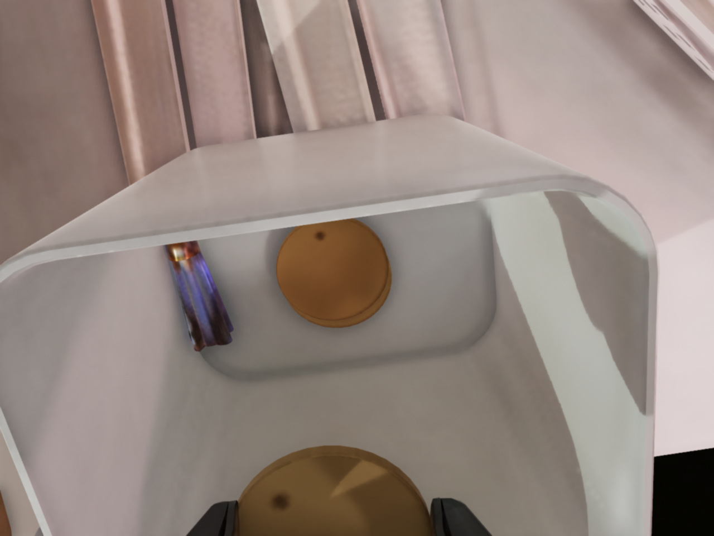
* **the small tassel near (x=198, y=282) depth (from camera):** 17.3 centimeters.
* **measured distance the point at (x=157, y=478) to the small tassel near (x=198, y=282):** 4.5 centimeters.
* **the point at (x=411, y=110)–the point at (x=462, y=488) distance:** 8.4 centimeters.
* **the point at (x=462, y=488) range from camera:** 15.1 centimeters.
